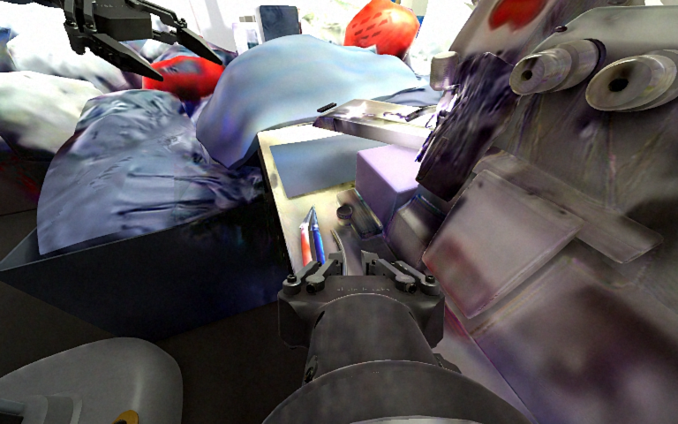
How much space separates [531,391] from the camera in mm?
156

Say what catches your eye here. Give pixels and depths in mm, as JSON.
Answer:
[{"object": "dark box", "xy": [146, 291], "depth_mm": 690}, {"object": "thread snips", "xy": [317, 234], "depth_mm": 275}]

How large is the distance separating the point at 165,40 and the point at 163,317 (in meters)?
0.916

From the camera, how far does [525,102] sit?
0.469ft

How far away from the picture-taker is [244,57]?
2.282 feet

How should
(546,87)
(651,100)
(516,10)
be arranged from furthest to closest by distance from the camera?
(516,10) > (546,87) > (651,100)

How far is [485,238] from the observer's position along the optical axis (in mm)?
154

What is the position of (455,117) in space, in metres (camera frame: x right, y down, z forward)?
(0.100, -0.081, 0.180)

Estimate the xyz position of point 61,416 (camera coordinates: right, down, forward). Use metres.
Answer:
(-0.652, 0.480, 0.497)

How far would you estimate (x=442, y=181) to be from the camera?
189mm

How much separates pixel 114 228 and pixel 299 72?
66.1cm

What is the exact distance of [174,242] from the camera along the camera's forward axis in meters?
0.612

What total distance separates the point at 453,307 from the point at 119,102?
1.326 meters

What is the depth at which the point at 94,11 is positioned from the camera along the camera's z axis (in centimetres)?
22.3

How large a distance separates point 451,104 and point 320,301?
7.83 inches

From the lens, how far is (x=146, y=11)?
0.268 metres

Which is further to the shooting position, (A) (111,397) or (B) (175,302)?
(B) (175,302)

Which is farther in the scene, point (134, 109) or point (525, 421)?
point (134, 109)
